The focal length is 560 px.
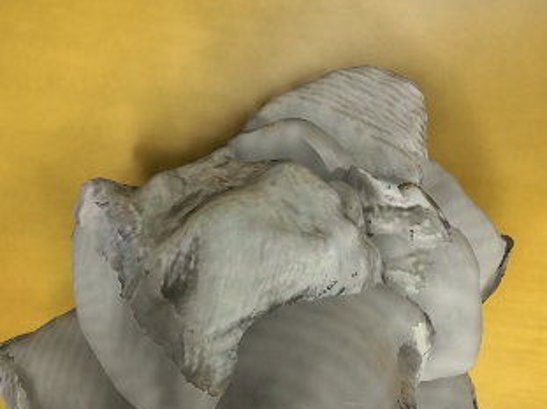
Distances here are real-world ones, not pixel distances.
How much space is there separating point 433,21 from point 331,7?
4.5cm

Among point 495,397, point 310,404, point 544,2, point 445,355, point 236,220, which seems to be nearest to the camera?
point 310,404

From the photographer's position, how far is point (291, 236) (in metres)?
0.168

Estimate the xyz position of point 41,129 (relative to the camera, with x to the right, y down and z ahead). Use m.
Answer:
(-0.108, -0.035, 0.268)

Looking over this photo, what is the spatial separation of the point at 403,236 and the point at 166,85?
0.439 ft

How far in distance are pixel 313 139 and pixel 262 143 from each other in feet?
0.068

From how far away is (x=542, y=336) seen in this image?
27.6 cm

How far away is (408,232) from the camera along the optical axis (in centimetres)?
18.4

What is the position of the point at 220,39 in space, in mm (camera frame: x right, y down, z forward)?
(-23, -74, 250)

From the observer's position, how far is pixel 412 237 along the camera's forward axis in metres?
0.190

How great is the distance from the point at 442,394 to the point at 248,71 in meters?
0.157

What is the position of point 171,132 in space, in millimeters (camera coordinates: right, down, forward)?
(-47, -34, 263)

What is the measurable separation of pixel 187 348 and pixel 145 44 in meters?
0.147

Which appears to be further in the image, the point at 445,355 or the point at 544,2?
the point at 544,2

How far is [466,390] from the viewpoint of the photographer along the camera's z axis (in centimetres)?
20.7

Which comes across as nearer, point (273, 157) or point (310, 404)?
point (310, 404)

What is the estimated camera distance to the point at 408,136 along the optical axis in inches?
8.38

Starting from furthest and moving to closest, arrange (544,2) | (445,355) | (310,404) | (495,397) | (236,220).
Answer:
(495,397), (544,2), (445,355), (236,220), (310,404)

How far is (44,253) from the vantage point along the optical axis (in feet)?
0.937

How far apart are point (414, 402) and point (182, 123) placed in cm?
15.9

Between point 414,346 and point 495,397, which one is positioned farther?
point 495,397

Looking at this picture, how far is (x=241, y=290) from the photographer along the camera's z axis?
163 millimetres

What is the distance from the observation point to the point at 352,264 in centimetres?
17.6
